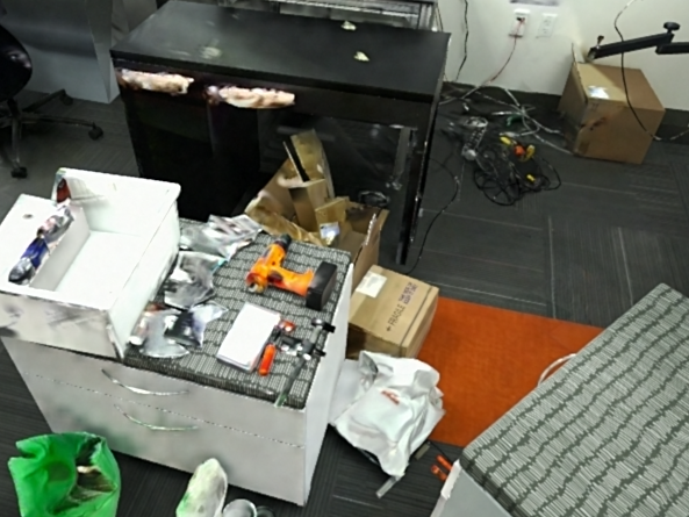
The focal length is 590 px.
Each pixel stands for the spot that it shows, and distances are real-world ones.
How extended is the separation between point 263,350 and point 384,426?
0.550 m

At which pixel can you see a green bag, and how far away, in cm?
[51, 492], 135.1 cm

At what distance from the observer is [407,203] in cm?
216.4

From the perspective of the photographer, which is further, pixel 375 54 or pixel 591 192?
pixel 591 192

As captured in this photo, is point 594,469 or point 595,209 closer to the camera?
point 594,469

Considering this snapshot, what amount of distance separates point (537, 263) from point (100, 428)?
1732 millimetres

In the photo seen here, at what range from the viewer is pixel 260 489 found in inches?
61.26

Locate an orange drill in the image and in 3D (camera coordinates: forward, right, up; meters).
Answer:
[309,284], at (1.366, -0.084, -0.060)

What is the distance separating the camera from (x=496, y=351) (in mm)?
2074

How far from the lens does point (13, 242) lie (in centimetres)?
137.2

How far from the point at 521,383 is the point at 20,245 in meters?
1.553

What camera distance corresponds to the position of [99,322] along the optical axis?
117.9 centimetres

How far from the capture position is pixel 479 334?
212.8cm

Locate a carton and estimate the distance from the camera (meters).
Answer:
[598, 99], 2.847 meters

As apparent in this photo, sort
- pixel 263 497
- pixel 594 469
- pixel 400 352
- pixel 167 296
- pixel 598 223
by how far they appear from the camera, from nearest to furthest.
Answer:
pixel 594 469, pixel 167 296, pixel 263 497, pixel 400 352, pixel 598 223

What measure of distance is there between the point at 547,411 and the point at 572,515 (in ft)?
0.688

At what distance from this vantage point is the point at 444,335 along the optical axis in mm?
2114

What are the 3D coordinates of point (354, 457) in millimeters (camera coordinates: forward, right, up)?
(1748, 27, -591)

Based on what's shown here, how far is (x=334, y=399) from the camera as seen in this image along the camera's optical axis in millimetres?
1734

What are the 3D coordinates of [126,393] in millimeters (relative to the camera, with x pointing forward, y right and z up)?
(1385, -529, -326)
